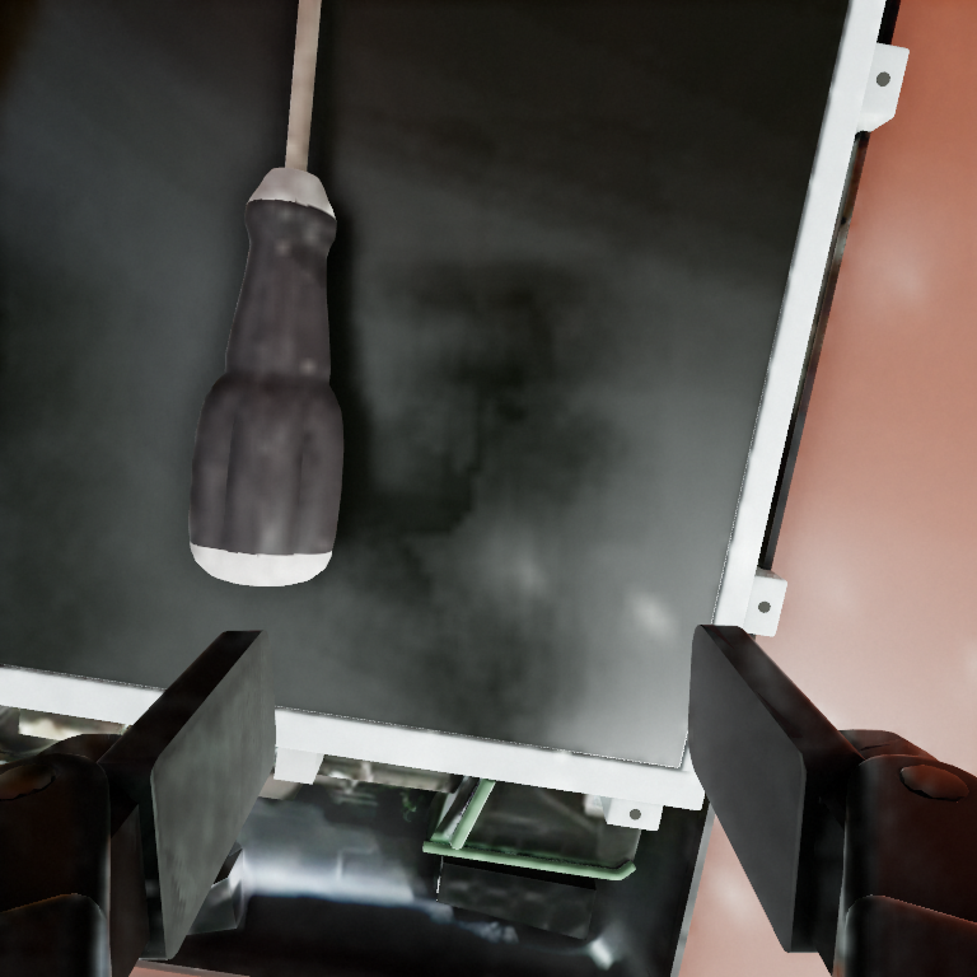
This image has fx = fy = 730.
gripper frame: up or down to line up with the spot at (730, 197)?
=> Up.
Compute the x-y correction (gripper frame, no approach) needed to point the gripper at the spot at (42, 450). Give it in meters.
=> Left: 0.113 meters and up: 0.025 meters.
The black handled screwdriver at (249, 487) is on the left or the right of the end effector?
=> Left.
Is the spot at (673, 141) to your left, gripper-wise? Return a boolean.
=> False
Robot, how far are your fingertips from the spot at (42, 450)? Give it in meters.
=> Roughly 0.139 meters.
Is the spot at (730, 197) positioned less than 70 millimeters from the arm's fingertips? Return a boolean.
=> False
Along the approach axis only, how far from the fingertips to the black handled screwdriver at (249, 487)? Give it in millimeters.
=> Roughly 42 millimeters.
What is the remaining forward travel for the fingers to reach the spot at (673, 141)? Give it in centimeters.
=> Roughly 8.0 centimeters.
